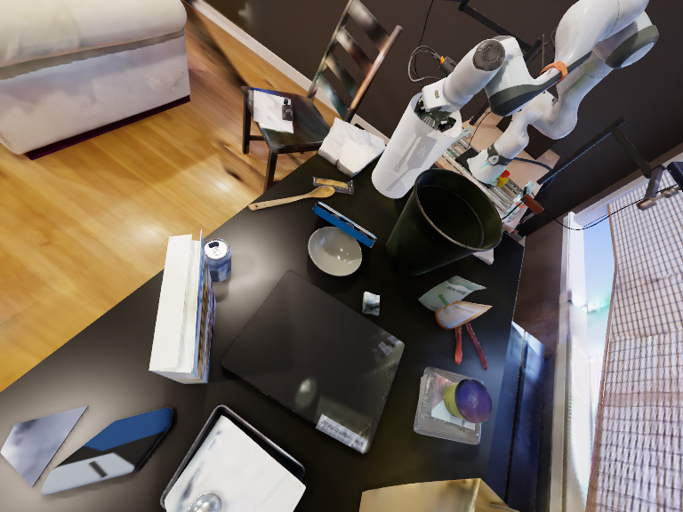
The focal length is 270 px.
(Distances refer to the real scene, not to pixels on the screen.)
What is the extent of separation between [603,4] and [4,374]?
2.162m

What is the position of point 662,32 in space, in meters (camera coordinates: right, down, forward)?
(1.646, -1.145, 1.391)

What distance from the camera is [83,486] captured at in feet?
1.484

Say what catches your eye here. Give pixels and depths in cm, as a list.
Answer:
- black chair (309, 131): 159.0 cm
- tub (448, 395): 66.0 cm
- black laptop (300, 367): 63.4 cm

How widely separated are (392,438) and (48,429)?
0.667 metres

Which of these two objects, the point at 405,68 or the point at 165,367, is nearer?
the point at 165,367

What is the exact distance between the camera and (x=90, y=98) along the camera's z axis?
56.46 inches

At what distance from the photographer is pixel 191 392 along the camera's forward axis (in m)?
0.562

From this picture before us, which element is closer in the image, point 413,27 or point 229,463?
point 229,463

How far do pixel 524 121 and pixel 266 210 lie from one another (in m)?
1.078

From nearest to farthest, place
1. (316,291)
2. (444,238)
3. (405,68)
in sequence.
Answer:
(444,238) → (316,291) → (405,68)

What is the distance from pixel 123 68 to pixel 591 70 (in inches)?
83.54

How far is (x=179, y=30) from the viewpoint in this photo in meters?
1.590

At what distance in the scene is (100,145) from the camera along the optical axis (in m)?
1.586

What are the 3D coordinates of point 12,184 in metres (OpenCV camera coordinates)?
(-1.605, -0.350, 1.327)

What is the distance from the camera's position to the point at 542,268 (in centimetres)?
195.9

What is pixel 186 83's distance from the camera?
1855 millimetres

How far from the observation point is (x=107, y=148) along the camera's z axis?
1.589 m
